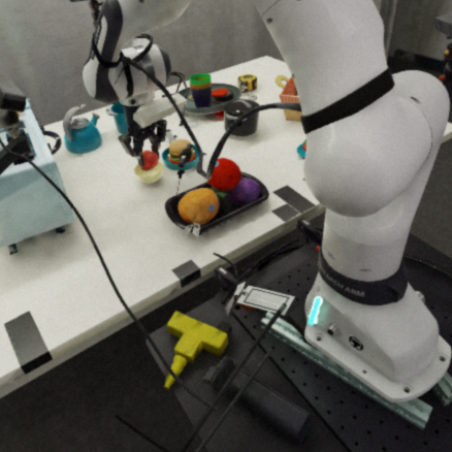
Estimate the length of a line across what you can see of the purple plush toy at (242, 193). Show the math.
True span: about 7.6 cm
Edge pixels: (233, 202), (256, 182)
Span in pixels = sqrt((256 - 233)^2 + (202 - 182)^2) = 30 px
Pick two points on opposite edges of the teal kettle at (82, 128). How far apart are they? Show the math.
True span: about 10.3 cm
Edge pixels: (64, 131), (96, 127)
Span in pixels = sqrt((96 - 64)^2 + (131 - 127)^2) = 32 px
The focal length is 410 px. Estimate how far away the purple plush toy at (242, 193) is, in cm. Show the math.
Distance from the camera = focal length * true span / span in pixels = 410 * 7.6 / 30 = 103.9 cm
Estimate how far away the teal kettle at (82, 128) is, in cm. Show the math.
Distance from the camera = focal length * true span / span in pixels = 410 * 10.3 / 32 = 132.0 cm
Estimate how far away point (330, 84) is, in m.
0.425
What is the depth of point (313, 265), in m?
0.827
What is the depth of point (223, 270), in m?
0.792
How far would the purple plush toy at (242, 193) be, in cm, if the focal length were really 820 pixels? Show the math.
Distance from the camera = focal length * true span / span in pixels = 820 * 7.6 / 30 = 207.7 cm
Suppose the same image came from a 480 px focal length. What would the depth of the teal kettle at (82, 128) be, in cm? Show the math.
Distance from the camera = focal length * true span / span in pixels = 480 * 10.3 / 32 = 154.5 cm
